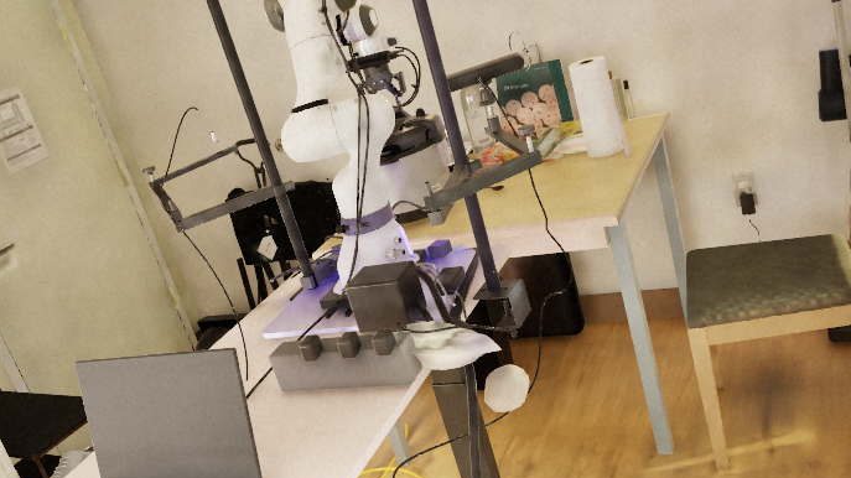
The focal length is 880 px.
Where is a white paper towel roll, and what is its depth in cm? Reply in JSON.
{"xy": [590, 74], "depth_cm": 253.8}
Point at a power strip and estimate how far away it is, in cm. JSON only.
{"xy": [332, 357], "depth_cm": 157.2}
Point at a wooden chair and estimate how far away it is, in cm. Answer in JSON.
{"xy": [821, 284], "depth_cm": 216.0}
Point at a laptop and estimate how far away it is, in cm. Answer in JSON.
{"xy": [151, 458], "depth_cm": 143.1}
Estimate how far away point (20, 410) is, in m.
2.91
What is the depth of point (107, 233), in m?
3.75
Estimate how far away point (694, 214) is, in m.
3.01
